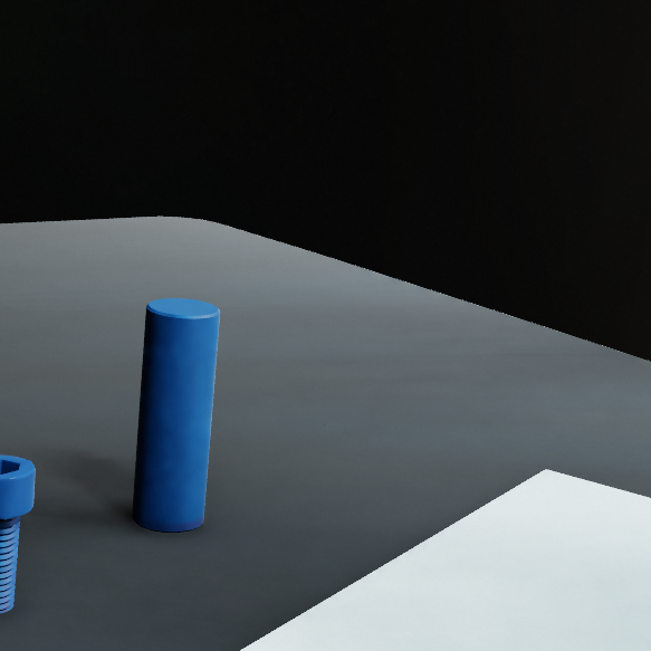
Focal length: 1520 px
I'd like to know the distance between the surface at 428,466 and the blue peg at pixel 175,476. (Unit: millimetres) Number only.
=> 86
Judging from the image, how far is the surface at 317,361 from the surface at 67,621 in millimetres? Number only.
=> 203
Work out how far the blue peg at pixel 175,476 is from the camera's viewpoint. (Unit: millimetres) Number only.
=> 331
